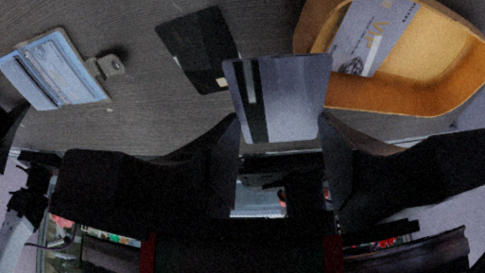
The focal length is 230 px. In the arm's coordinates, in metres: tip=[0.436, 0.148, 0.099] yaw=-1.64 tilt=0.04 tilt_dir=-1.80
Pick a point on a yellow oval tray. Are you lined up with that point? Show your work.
Yellow oval tray: pixel (416, 65)
Going straight down, the gripper lands at: (273, 49)
Error right in the image: about 0.139 m
Error up in the image: about -0.024 m
Image right, in the arm's axes = (cos(yaw), sin(yaw)) = (cos(-1.64), sin(-1.64)) = (-0.069, -0.998)
Image up, in the arm's axes = (-sin(yaw), cos(yaw)) = (0.998, -0.069)
Move = error right * image right + error up * image up = 0.139 * (-0.069, -0.998) + (-0.024) * (0.998, -0.069) = (-0.034, -0.137) m
New position = tip + move = (0.436, 0.148) + (-0.034, -0.137) = (0.402, 0.011) m
Length of the move = sqrt((-0.034)^2 + (-0.137)^2) = 0.141 m
Lined up (within 0.02 m)? 0.141 >= 0.02, so no
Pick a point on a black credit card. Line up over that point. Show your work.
Black credit card: pixel (201, 28)
Going straight down, the gripper lands at: (273, 49)
Error right in the image: about -0.051 m
Error up in the image: about 0.029 m
Image right, in the arm's axes = (cos(yaw), sin(yaw)) = (cos(-1.64), sin(-1.64)) = (-0.069, -0.998)
Image up, in the arm's axes = (-sin(yaw), cos(yaw)) = (0.998, -0.069)
Move = error right * image right + error up * image up = -0.051 * (-0.069, -0.998) + 0.029 * (0.998, -0.069) = (0.032, 0.049) m
New position = tip + move = (0.436, 0.148) + (0.032, 0.049) = (0.468, 0.197) m
Length of the move = sqrt(0.032^2 + 0.049^2) = 0.059 m
Lined up before moving (within 0.02 m)? 0.059 >= 0.02, so no
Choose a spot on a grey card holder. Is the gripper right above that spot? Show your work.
Grey card holder: pixel (47, 45)
Going straight down, the gripper lands at: (273, 49)
Error right in the image: about -0.201 m
Error up in the image: about 0.055 m
Image right, in the arm's axes = (cos(yaw), sin(yaw)) = (cos(-1.64), sin(-1.64)) = (-0.069, -0.998)
Image up, in the arm's axes = (-sin(yaw), cos(yaw)) = (0.998, -0.069)
Move = error right * image right + error up * image up = -0.201 * (-0.069, -0.998) + 0.055 * (0.998, -0.069) = (0.069, 0.197) m
New position = tip + move = (0.436, 0.148) + (0.069, 0.197) = (0.505, 0.345) m
Length of the move = sqrt(0.069^2 + 0.197^2) = 0.209 m
Lined up (within 0.02 m)? 0.209 >= 0.02, so no
